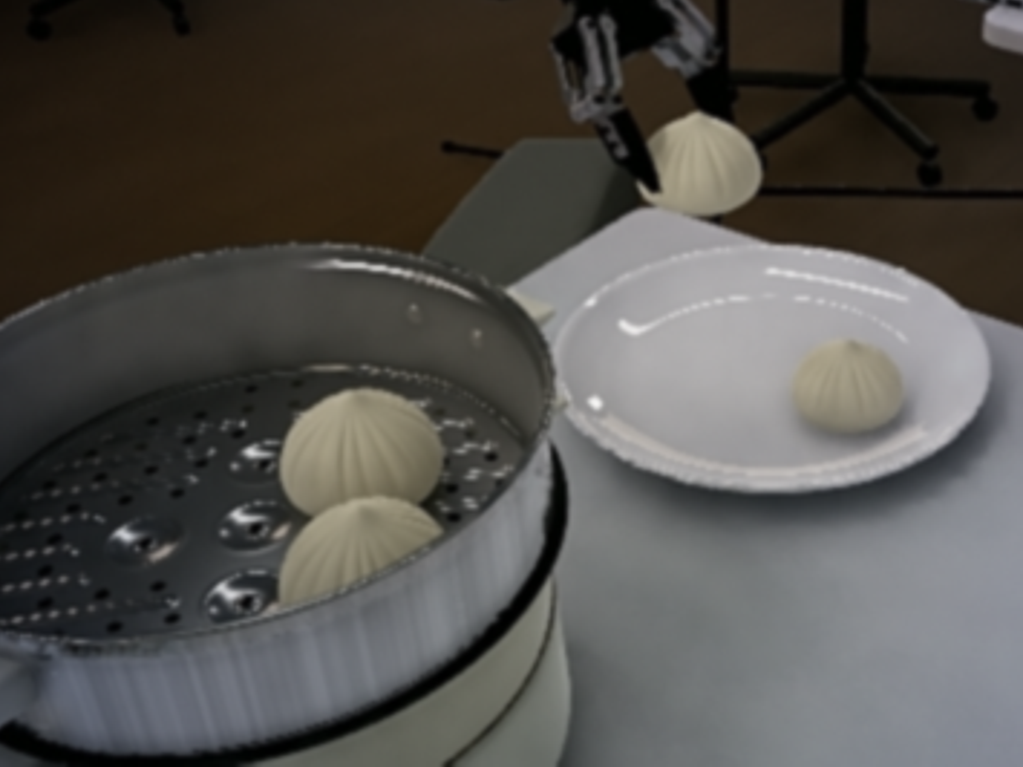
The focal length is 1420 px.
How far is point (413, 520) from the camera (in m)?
0.625
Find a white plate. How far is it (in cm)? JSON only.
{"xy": [695, 330], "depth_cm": 108.0}
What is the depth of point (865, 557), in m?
0.873
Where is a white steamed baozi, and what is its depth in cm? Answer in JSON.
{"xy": [718, 183], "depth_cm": 86.0}
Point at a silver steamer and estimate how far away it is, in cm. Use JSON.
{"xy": [206, 557], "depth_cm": 66.4}
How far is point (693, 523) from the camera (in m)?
0.903
